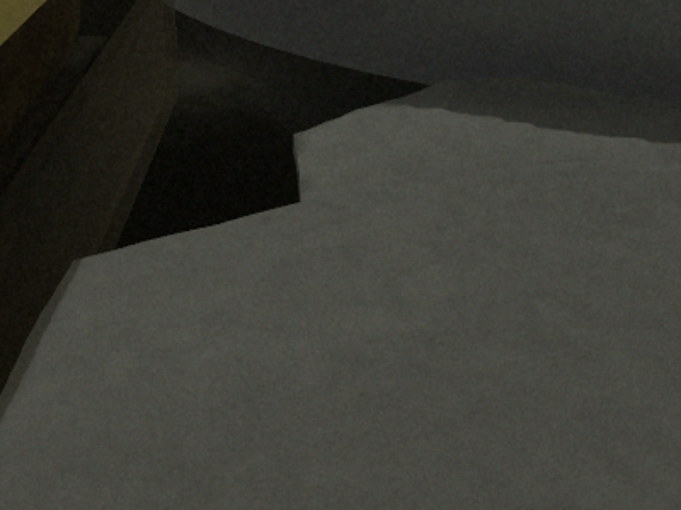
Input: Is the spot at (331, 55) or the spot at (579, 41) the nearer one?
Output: spot at (579, 41)
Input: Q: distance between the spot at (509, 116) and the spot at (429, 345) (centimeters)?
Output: 9.8
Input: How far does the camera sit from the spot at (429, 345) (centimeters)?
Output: 10.8
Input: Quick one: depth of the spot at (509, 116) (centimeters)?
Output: 19.2
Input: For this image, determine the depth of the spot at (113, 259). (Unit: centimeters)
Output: 12.7
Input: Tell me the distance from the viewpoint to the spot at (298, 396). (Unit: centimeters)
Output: 10.0
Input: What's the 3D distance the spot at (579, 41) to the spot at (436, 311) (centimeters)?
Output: 10.9
